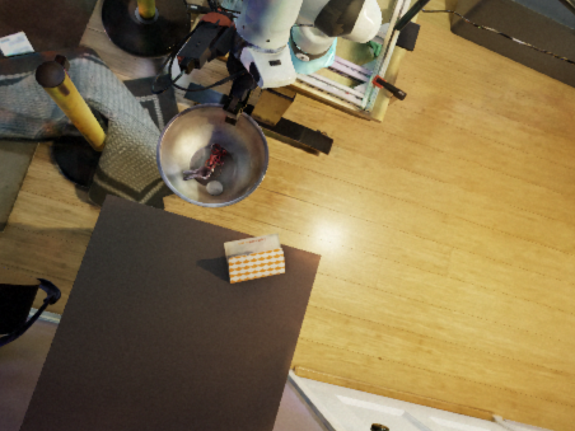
Q1. Give me the difference in range between the barrier post at <127, 10> and the folded paper packet at <261, 258>, the first being farther.
A1. Approx. 142 centimeters.

Q2. Give me the difference in range between the point at <396, 157> and the silver metal bowl at <238, 182>, the first being farther.
A2. Approx. 150 centimeters.

Q3. Give me the difference in range between the point at <428, 235> and the point at <396, 0>, the first being farther.
A3. Approx. 88 centimeters.

Q4. Give me the difference in range between the point at <126, 135> and the dark brown cabinet at <195, 403>, the first being farther.
A4. Approx. 122 centimeters.

Q5. From where this photo was taken, how far away is the point at <186, 29>?
A5. Approx. 250 centimeters.

